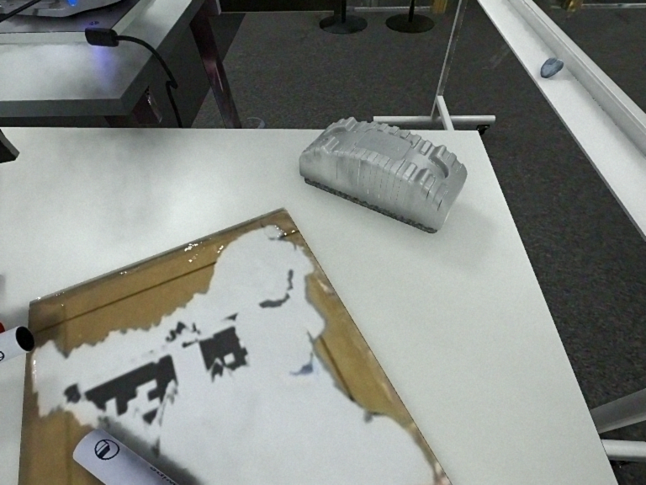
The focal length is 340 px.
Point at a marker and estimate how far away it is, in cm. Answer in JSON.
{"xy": [23, 344], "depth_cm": 21.2}
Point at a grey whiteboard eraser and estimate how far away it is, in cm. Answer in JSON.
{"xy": [424, 178], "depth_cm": 25.5}
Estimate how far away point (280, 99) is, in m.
1.830
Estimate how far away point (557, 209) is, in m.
1.288
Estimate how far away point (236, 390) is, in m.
0.210
